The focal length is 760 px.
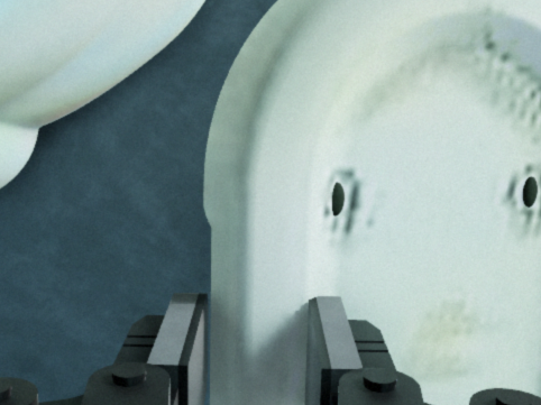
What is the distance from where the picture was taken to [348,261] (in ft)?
0.516

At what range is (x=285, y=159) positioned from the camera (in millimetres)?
143

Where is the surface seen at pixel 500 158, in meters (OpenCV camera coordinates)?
(0.050, -0.010, 0.166)

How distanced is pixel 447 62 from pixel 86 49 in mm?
97

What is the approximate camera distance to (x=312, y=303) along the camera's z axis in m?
0.149

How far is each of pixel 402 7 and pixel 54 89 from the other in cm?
10.2

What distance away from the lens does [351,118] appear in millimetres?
150

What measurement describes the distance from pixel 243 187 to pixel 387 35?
40 mm

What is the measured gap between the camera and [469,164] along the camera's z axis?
16.3 cm

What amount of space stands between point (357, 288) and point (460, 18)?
58 mm

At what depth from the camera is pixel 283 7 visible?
0.147 meters

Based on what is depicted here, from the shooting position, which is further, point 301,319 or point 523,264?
point 523,264

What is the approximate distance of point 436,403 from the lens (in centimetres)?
17.3

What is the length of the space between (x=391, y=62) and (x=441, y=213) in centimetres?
3.5

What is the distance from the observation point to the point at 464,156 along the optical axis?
16.2 cm

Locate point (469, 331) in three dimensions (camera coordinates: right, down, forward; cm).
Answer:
(4.5, 2.9, 17.2)

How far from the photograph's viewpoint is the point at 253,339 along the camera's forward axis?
0.486ft

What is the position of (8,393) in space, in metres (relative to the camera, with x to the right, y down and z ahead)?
(-0.036, 0.026, 0.106)

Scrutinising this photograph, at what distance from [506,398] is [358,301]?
55 millimetres
